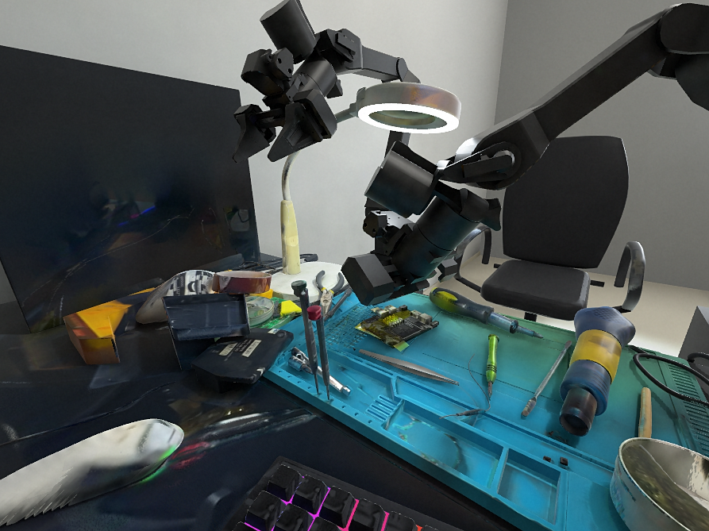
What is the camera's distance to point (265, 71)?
0.393 metres

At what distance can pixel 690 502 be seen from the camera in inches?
6.83

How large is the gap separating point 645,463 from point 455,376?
0.157m

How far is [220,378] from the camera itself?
306 mm

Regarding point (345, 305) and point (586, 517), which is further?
point (345, 305)

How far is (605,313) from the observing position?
37.1 centimetres

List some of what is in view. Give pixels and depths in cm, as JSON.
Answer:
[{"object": "white computer mouse", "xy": [107, 472], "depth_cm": 22.1}, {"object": "black plastic case", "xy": [202, 313], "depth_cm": 39.5}, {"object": "white magnifier lamp", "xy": [379, 102], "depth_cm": 34.0}, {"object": "black office chair", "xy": [590, 175], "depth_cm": 123.7}, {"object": "flat black box", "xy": [245, 351], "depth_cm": 34.3}, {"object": "red-capped screwdriver", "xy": [314, 317], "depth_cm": 25.0}]

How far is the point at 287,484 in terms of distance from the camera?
0.612 feet

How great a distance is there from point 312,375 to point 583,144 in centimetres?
150.3

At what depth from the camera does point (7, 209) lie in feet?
1.321

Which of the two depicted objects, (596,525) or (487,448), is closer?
(596,525)

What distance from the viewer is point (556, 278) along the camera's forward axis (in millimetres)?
1216

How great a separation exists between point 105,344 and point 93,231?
0.221 m

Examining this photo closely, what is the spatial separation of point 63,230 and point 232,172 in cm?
29.5

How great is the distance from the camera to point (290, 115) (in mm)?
394

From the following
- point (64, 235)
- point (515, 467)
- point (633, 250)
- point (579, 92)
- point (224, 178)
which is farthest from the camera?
point (633, 250)

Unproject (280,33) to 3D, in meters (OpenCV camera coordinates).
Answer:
(-0.102, -0.322, 0.412)

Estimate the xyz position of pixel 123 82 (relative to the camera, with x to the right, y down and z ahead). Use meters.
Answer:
(-0.364, -0.288, 0.470)
